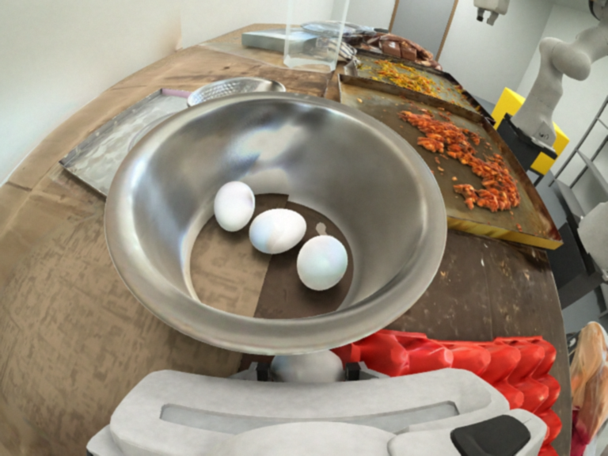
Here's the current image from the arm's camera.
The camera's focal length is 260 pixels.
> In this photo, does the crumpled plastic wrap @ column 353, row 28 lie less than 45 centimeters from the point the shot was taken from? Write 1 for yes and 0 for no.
0
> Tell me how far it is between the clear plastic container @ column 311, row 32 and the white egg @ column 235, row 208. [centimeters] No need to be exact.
That's roughly 56 centimeters.
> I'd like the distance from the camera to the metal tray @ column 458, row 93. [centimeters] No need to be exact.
About 77 centimeters from the camera.
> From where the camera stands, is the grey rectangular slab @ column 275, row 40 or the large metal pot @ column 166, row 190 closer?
That's the large metal pot.
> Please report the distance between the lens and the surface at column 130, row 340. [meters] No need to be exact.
About 0.20 meters from the camera.
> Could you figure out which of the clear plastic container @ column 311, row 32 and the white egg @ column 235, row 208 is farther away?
My answer is the clear plastic container.
